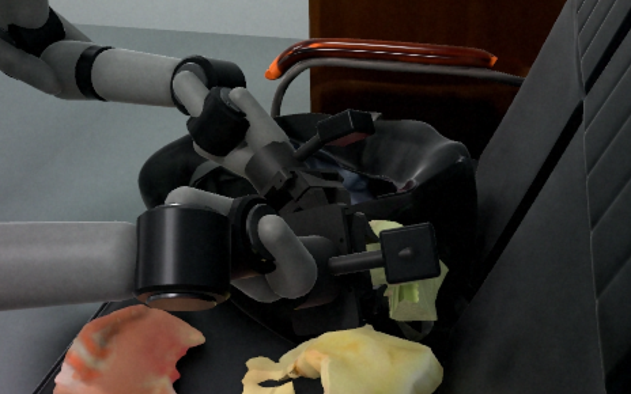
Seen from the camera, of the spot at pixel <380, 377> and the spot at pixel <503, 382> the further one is the spot at pixel <380, 377>.
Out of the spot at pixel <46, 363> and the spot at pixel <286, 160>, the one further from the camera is the spot at pixel <46, 363>.
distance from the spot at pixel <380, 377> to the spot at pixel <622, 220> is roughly 16 inches
